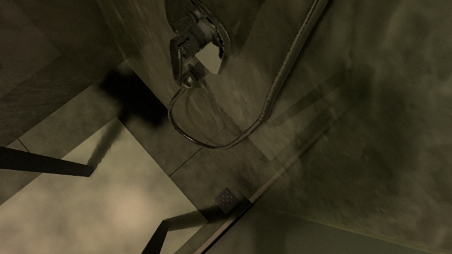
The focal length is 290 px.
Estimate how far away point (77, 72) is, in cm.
137.4
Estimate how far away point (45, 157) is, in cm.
99.3
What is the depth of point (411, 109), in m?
0.281
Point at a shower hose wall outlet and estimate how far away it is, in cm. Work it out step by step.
Position in the image: (189, 79)
Edges: (187, 65), (193, 85)
Span in the image = sqrt((193 - 187)^2 + (85 - 65)^2) = 21 px
True span ≈ 5.5 cm
Depth = focal length * true span / span in the image = 290 * 5.5 / 21 = 76.0 cm
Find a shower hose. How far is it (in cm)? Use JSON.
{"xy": [306, 27], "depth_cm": 29.2}
